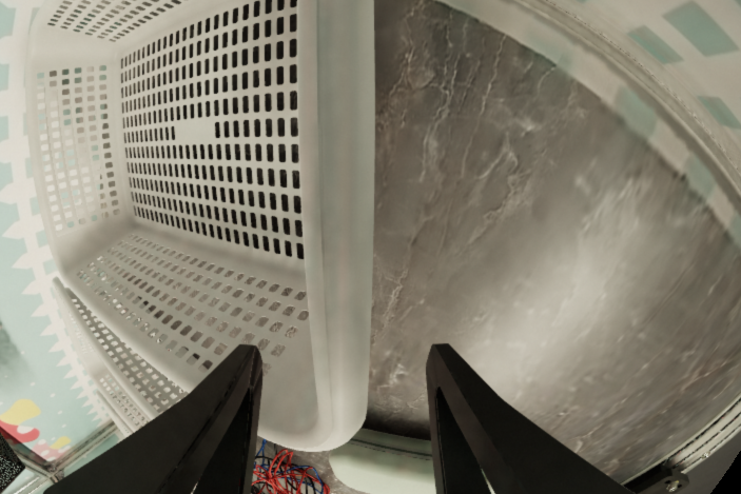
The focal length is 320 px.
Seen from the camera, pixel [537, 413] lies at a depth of 7 in.
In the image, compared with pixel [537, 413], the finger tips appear higher.
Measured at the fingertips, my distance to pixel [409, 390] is 6 in.
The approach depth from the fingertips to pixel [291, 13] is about 5 in.
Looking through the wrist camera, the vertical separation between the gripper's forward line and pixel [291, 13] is 5 in up.
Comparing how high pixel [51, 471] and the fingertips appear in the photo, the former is lower.
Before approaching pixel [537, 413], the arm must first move 6 in to the right and 5 in down.
